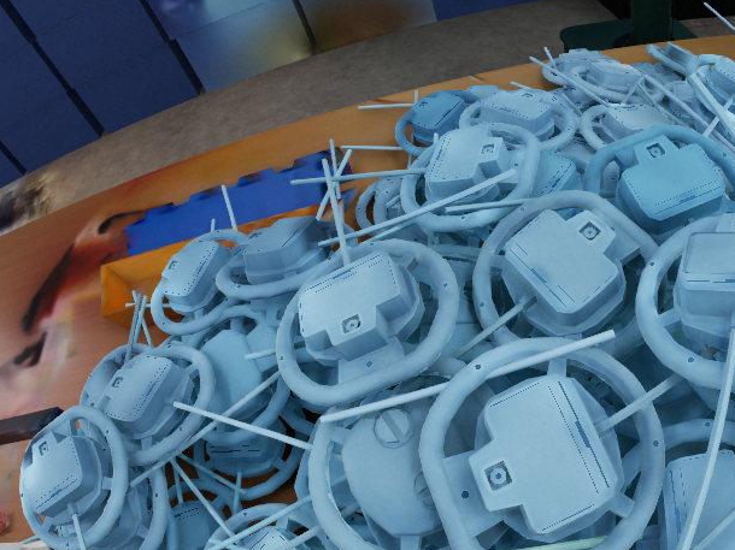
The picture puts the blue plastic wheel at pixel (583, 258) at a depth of 23.4 cm.
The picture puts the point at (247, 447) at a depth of 37.4 cm.
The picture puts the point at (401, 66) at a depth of 211.9 cm.
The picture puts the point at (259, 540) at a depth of 29.0 cm.
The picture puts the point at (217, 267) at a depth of 39.1 cm.
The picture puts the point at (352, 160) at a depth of 59.4 cm.
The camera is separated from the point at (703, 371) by 16.5 cm.
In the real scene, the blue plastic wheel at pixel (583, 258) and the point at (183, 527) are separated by 33.4 cm, point to point.
